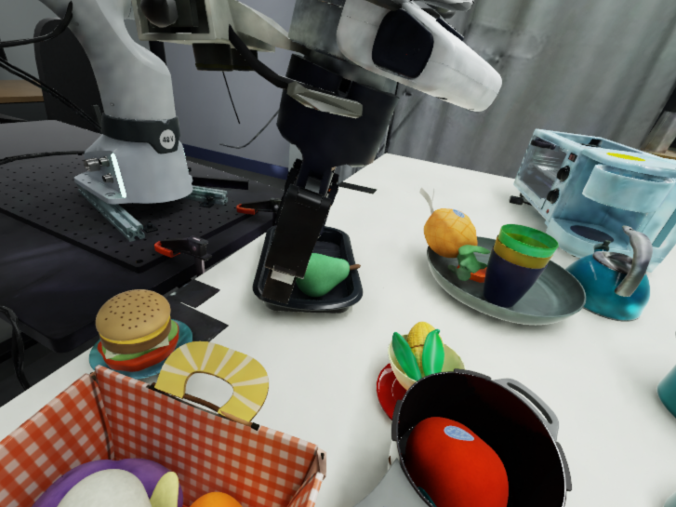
which is deeper the orange plush pineapple located at <447, 236> or the point at <324, 231> Answer: point at <324, 231>
Which of the burger tomato located at <133, 365> and the point at <234, 332> is the camera farther from? Answer: point at <234, 332>
i need the depth for the toy burger located at <127, 308>
In cm, please. No need to be exact. Leave out the unit. Answer: 33
the depth at the point at <157, 188>, in cm? No need to be exact. Leave out the unit. Answer: 59
The toy burger located at <127, 308> from the point at <157, 188>, distance, in cm? No need to be exact. Leave out the unit. Answer: 33
